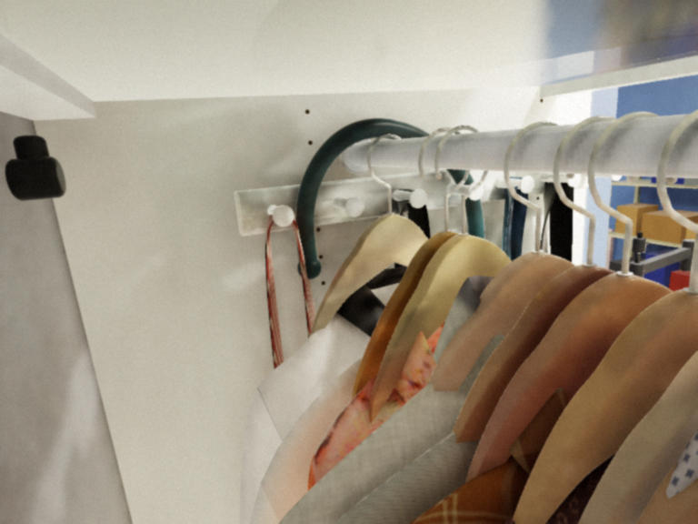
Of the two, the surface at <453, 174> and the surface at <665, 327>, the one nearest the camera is the surface at <665, 327>.
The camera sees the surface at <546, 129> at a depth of 0.232 meters.
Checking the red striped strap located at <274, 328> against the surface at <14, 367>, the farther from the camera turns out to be the red striped strap located at <274, 328>.
